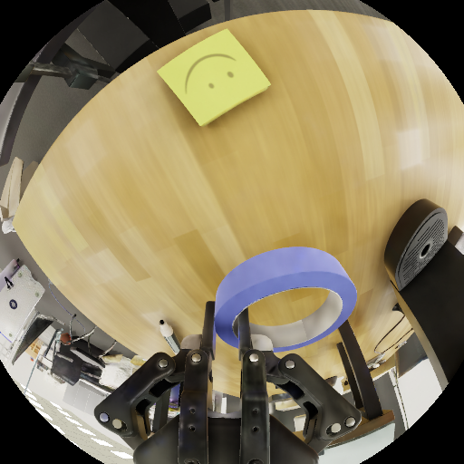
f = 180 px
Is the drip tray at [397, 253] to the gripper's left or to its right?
right
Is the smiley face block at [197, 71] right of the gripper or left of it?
left
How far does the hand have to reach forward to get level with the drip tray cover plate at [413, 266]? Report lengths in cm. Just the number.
2.7
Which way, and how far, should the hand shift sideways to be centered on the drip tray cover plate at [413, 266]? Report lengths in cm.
23.9 right
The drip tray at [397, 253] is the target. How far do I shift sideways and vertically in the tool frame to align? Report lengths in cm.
19.1 right, 1.6 up
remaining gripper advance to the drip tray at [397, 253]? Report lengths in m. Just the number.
0.035
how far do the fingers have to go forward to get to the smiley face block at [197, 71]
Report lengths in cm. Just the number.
3.6
